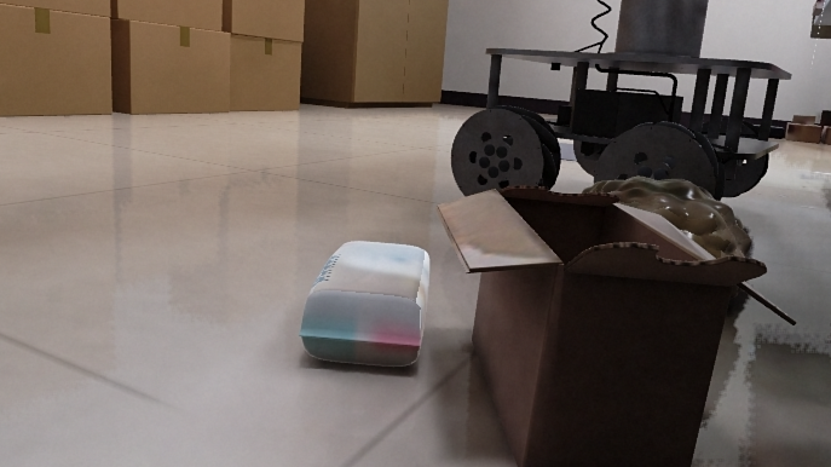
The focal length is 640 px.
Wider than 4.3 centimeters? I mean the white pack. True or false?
True
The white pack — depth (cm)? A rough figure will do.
Roughly 52 centimeters
